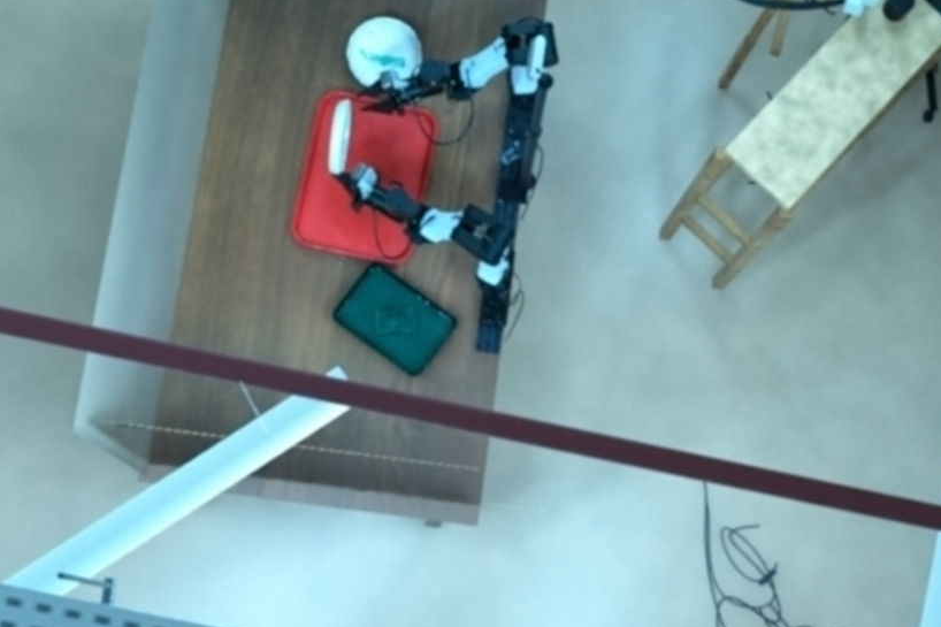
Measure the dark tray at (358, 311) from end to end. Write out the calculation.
Real size ≈ 26.4 cm
Edge pixels: (351, 287), (438, 350)
Size in pixels = sqrt((438 - 351)^2 + (350 - 287)^2) = 107 px
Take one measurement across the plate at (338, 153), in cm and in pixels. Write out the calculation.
Real size ≈ 17.0 cm
Edge pixels: (335, 173), (343, 101)
Size in pixels = sqrt((343 - 335)^2 + (173 - 101)^2) = 72 px
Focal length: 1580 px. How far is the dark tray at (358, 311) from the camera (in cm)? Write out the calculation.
Depth = focal length * real size / size in pixels = 1580 * 26.4 / 107 = 389.8 cm
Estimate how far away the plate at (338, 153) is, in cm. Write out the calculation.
Depth = focal length * real size / size in pixels = 1580 * 17.0 / 72 = 373.1 cm
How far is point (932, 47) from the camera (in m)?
4.100
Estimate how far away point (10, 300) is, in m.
4.554
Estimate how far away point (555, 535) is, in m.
4.625
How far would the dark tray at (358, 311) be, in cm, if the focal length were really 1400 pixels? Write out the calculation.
Depth = focal length * real size / size in pixels = 1400 * 26.4 / 107 = 345.4 cm
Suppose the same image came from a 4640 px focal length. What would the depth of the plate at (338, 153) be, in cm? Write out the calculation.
Depth = focal length * real size / size in pixels = 4640 * 17.0 / 72 = 1095.6 cm
